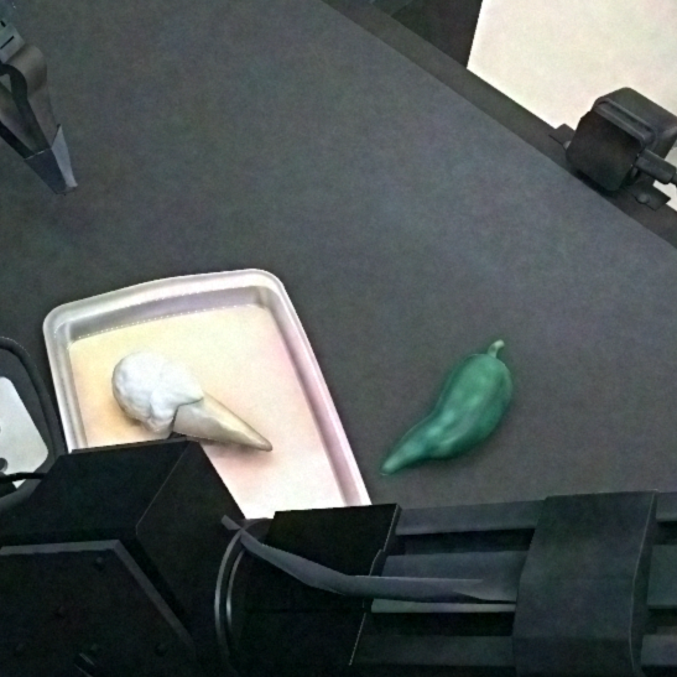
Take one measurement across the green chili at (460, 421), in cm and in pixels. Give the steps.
Actual span ≈ 3.2 cm
Edges: (437, 403), (483, 440)
Span in the image = √((483 - 437)² + (440 - 403)²) = 59 px
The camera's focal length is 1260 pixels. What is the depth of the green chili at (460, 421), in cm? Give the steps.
Depth = focal length × actual span / span in the image = 1260 × 3.2 / 59 = 68.3 cm
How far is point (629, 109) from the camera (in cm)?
79.0
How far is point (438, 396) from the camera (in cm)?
71.9
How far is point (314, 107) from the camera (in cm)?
87.4
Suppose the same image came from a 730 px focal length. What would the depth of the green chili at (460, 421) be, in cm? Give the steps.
Depth = focal length × actual span / span in the image = 730 × 3.2 / 59 = 39.6 cm
